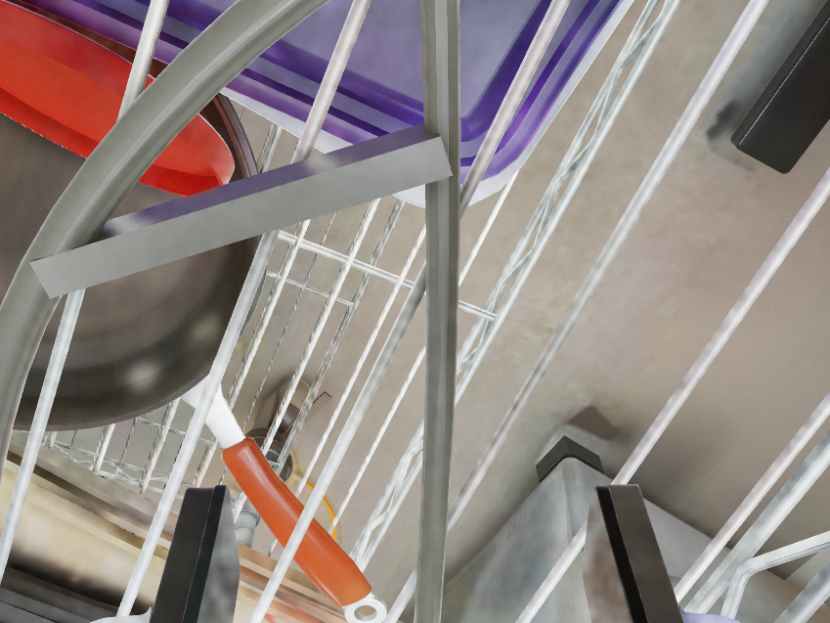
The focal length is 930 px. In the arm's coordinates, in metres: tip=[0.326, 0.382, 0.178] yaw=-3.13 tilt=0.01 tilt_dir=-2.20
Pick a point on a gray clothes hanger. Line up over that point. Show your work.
Gray clothes hanger: at (75, 245)
Going straight down, the gripper lands at: (400, 128)
Error right in the picture ~ -0.056 m
Error up in the picture ~ 0.044 m, after correcting for the viewing angle (in raw pixels, the point is below the landing spot)
Picture right, in the arm's axes = (cos(yaw), sin(yaw)) = (cos(-3.13), sin(-3.13)) = (-1.000, -0.012)
Picture up, in the arm's axes = (-sin(yaw), cos(yaw)) = (0.012, -1.000)
Move = error right * picture right + error up * picture up = -0.056 * (-1.000, -0.012) + 0.044 * (0.012, -1.000) = (0.057, -0.043) m
Target = tip + move = (0.326, 0.382) + (0.057, -0.043) = (0.383, 0.339) m
Distance to move = sqrt(0.057**2 + (-0.043)**2) = 0.071 m
Already lined up (within 0.02 m)? 0.071 >= 0.02, so no
